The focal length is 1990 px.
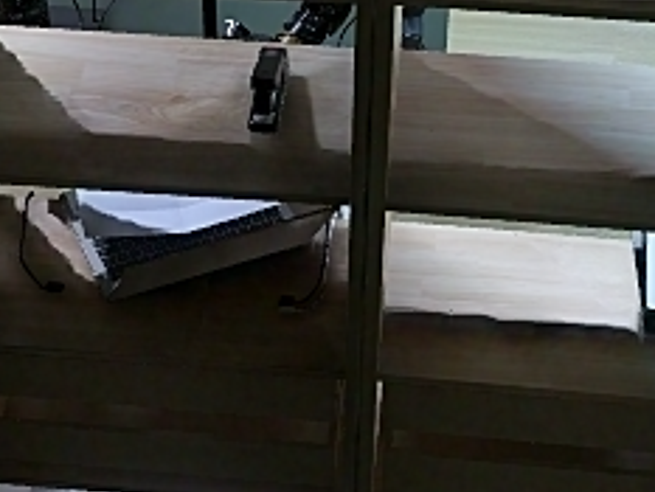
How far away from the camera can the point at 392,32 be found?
2333mm

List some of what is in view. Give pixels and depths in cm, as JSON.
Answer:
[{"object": "black stapler", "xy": [271, 99], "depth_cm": 260.7}]

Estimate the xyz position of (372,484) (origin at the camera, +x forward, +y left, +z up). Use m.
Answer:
(2.984, -0.067, -0.357)

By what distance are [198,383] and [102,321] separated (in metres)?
0.17

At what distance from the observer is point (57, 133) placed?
8.599ft

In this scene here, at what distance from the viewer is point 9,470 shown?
3.06 m

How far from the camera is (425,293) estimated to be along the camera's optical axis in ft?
9.49

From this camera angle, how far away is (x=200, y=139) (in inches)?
103.06

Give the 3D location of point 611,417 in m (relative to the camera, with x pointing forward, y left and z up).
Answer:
(2.834, -0.399, -0.242)

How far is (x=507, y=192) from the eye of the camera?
2.56m

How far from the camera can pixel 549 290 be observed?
2.90 m

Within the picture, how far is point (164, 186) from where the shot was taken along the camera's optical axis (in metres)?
2.56
